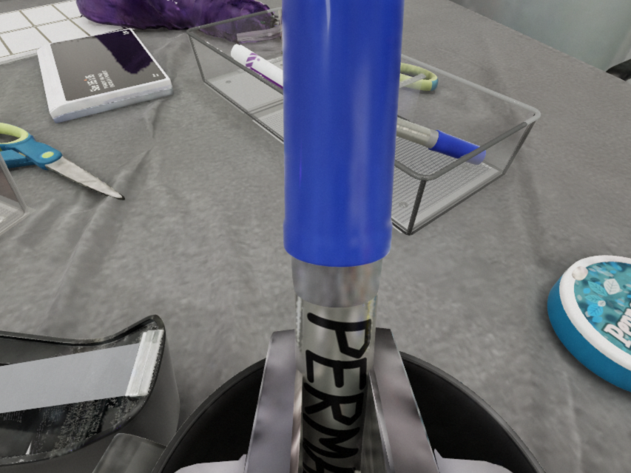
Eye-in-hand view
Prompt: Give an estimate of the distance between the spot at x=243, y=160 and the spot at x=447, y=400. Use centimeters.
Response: 27.9 centimeters.

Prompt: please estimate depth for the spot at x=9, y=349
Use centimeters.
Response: 15.9 centimeters.

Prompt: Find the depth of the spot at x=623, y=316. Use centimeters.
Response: 19.7 centimeters.

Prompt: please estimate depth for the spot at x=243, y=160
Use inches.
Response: 13.1 inches.

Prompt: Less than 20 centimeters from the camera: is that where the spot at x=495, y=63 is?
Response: No.

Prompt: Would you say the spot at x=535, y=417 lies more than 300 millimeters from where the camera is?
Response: No.

